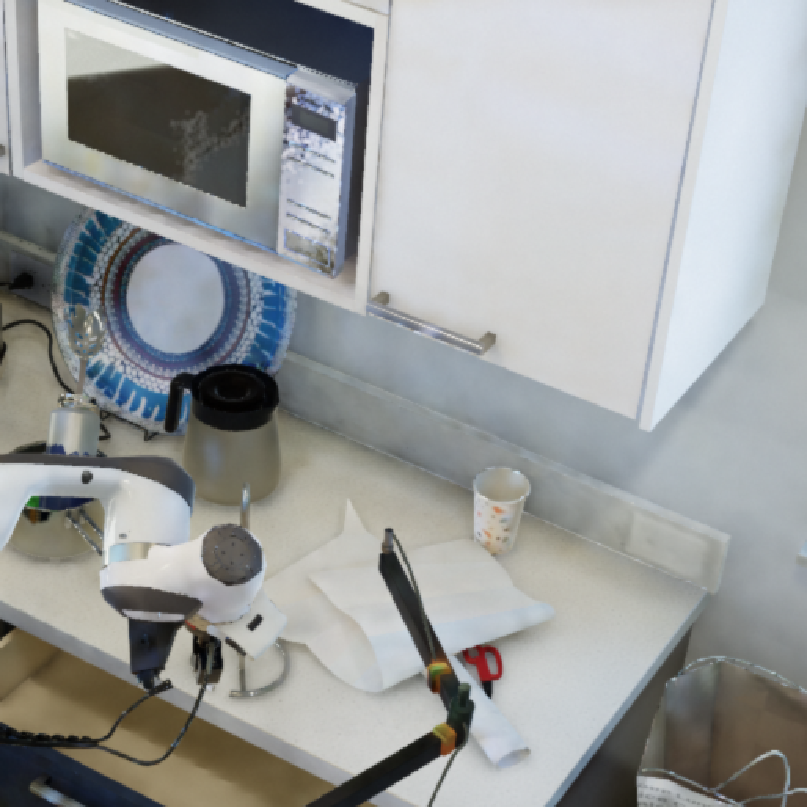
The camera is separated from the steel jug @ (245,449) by 10 ft.
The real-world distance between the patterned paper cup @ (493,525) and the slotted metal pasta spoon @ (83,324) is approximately 2 ft.
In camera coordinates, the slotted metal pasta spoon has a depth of 10 ft.
